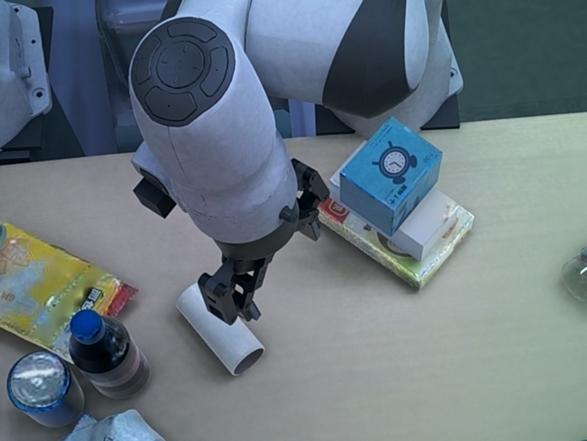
[request] For this image, determine the depth of the dark bottle near (122,362).
[reply] approximately 1.006 metres
[request] Distance of the dark blue can near (40,386) relative to the blue box near (396,186)?
[reply] approximately 0.405 metres
[request] Using depth, how far is the dark bottle near (122,362) from point (117,250)?
[reply] approximately 0.198 metres
